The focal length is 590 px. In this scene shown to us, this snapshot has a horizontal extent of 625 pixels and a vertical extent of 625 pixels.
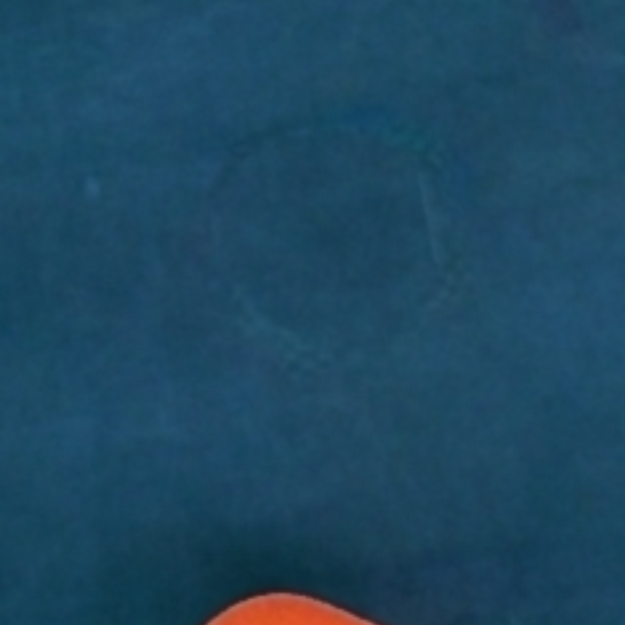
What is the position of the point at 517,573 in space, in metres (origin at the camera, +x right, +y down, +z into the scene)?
(0.071, 0.089, 0.206)

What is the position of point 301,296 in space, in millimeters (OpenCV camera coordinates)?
(-3, -7, 216)

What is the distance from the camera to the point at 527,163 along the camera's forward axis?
0.22 meters

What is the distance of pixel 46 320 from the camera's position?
0.719ft

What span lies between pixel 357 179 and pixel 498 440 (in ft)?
0.35

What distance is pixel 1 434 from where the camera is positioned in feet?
0.71

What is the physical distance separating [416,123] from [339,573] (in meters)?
0.17

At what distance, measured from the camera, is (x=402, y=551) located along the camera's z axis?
0.21 m

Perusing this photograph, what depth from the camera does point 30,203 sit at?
223mm

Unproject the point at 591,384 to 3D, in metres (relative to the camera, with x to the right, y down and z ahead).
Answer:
(0.101, 0.025, 0.210)

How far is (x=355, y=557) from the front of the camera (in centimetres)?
20.8

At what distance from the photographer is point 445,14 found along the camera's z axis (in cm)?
22.4

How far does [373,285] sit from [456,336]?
35mm

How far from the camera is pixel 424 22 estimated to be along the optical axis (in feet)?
0.74

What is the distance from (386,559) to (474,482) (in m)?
0.04

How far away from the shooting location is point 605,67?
0.22 m
